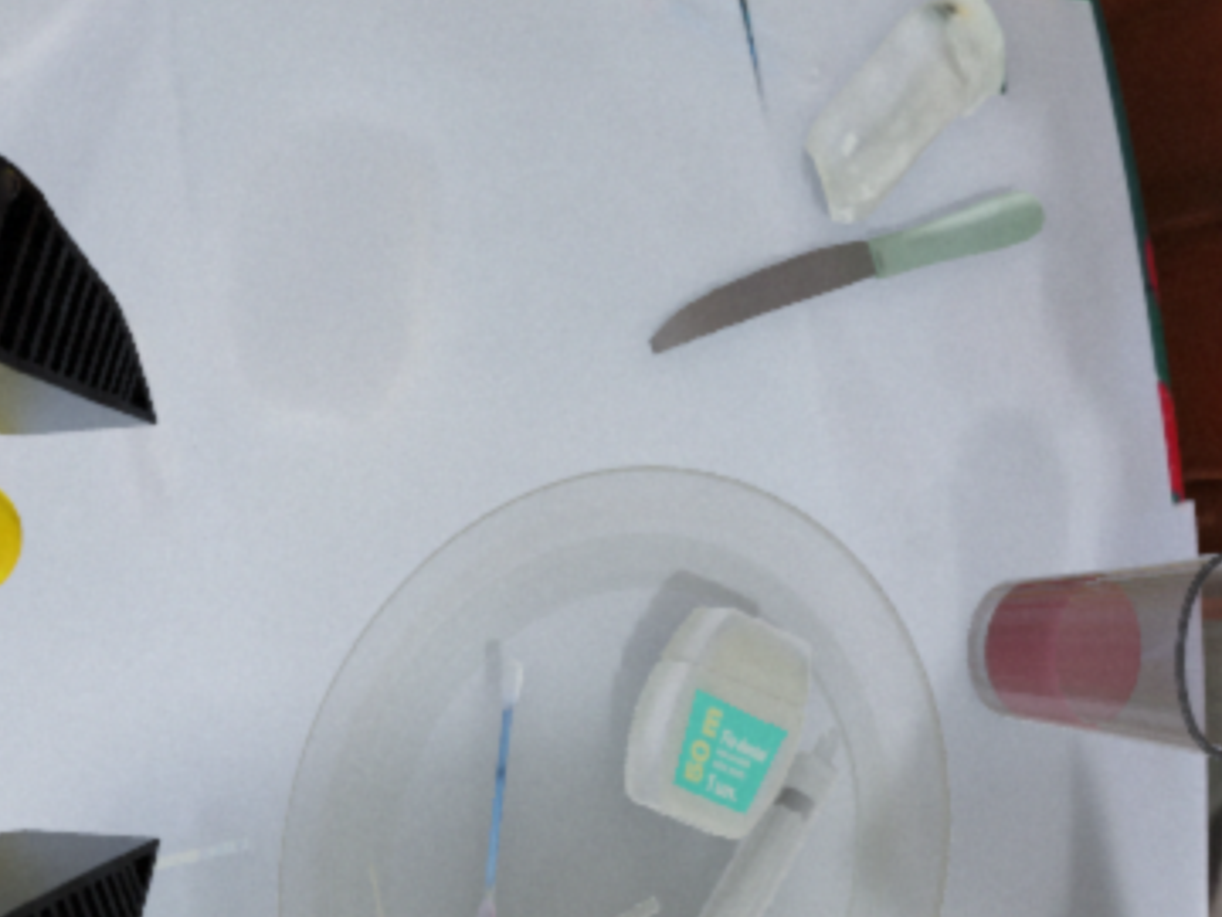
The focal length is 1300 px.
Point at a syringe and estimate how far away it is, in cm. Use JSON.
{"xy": [782, 816], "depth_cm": 39.2}
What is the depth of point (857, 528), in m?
0.438
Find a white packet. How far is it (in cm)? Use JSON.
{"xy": [965, 56], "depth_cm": 45.8}
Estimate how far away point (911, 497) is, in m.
0.453
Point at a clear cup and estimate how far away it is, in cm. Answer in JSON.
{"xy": [1115, 667], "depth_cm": 40.3}
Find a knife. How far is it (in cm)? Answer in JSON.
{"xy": [989, 215], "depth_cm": 46.4}
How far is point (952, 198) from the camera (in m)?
0.468
